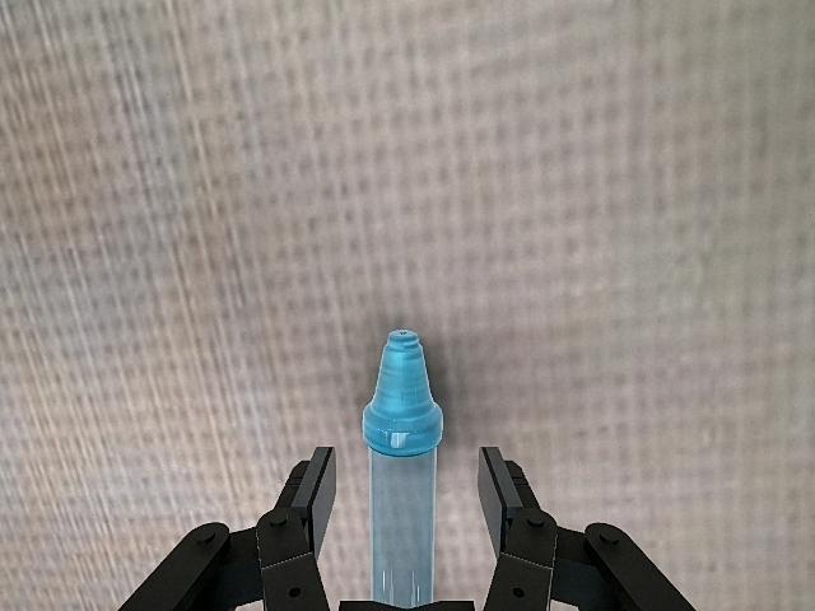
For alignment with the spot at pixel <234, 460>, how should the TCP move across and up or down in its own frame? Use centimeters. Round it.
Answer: The gripper should go 9 centimeters to the left and 2 centimeters down.
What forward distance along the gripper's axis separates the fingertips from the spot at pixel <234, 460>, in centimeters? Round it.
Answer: It's 4 centimeters.
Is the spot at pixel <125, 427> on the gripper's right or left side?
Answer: The spot at pixel <125, 427>? left.
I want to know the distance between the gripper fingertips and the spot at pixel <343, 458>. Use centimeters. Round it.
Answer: Approximately 4 centimeters.
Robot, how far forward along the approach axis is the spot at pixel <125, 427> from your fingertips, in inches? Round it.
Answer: About 2 inches.
